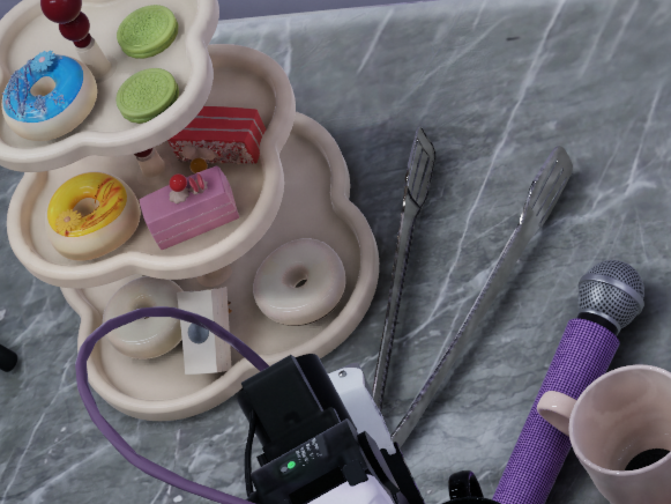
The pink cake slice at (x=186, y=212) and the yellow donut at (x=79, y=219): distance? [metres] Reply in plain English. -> I'd say 0.09 metres.
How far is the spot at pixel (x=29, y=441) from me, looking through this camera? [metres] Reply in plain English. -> It's 2.35 metres away.
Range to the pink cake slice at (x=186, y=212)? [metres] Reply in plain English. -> About 2.21 metres from the camera.
